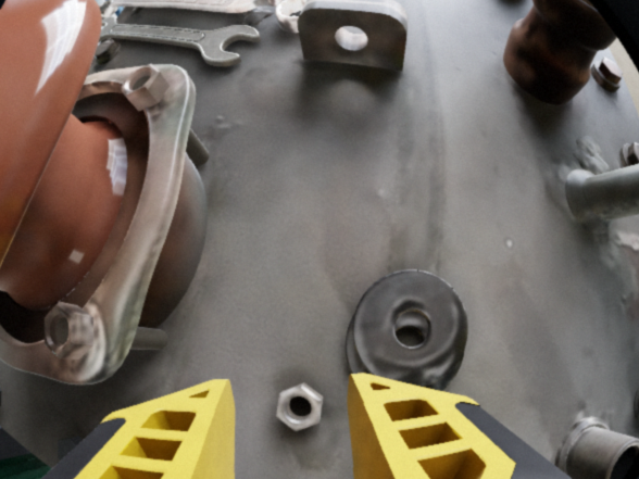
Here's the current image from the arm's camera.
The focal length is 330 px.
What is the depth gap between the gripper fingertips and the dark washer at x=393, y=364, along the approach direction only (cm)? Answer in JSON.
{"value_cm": 1.5}
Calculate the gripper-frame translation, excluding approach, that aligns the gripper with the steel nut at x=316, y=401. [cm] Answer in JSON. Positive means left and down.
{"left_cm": -0.9, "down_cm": 1.7}
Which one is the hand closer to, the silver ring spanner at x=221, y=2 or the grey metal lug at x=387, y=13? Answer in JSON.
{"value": "grey metal lug"}
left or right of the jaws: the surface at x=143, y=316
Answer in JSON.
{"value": "left"}
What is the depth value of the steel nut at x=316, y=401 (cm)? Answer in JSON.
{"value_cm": 10.8}
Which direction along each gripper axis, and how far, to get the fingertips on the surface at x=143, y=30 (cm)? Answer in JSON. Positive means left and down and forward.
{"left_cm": 10.2, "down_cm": -14.7, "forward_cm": 17.1}
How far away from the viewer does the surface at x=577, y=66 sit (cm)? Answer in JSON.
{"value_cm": 9.9}
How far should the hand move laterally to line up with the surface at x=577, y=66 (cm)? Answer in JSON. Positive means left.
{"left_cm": -14.0}
